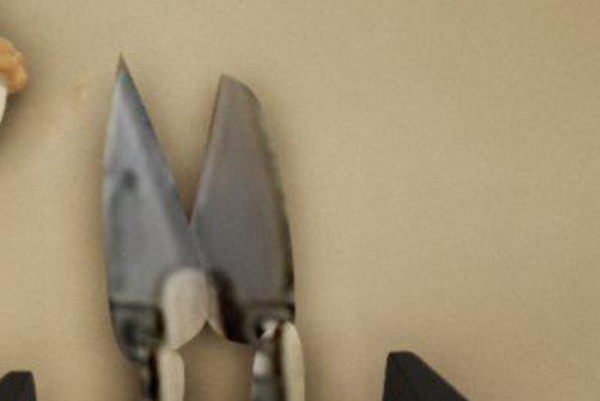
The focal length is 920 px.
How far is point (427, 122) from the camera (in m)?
0.134
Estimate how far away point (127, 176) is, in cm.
12.6
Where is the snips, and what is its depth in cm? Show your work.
Location: (238, 272)
Endpoints: (103, 253), (290, 234)
Span in the image = sqrt((290 - 103)^2 + (253 - 234)^2) = 188 px
Physical span: about 2.6 cm
Depth = focal length * physical span / span in the image = 920 * 2.6 / 188 = 12.7 cm
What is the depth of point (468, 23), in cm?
13.7
